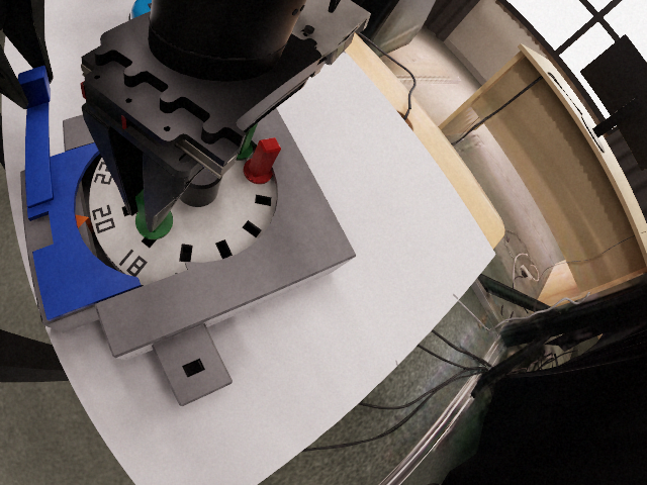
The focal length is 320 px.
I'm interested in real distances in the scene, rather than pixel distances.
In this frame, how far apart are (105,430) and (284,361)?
155 mm

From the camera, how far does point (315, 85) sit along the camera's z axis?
0.40 meters

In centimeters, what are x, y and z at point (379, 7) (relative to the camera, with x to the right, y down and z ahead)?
(29.7, -124.3, 137.1)

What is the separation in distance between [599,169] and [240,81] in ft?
5.19

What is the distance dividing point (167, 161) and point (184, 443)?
0.20 metres

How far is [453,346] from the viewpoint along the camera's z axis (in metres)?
1.18

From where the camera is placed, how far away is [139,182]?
15.0 centimetres

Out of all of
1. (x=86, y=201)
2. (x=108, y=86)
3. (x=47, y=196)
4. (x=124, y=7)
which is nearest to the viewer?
(x=108, y=86)

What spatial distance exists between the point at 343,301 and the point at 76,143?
10.53 inches

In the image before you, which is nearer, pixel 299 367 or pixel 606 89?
pixel 299 367

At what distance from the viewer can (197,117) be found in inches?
3.87

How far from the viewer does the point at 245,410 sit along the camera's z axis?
219mm

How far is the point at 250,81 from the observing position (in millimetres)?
107

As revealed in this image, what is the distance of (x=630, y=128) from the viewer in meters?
0.90

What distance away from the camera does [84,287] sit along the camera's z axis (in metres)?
0.16

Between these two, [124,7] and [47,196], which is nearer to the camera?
[47,196]

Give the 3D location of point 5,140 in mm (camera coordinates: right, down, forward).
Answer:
(-314, -100, 195)

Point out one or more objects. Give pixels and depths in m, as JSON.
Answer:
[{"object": "red peg", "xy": [267, 157], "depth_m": 0.234}]
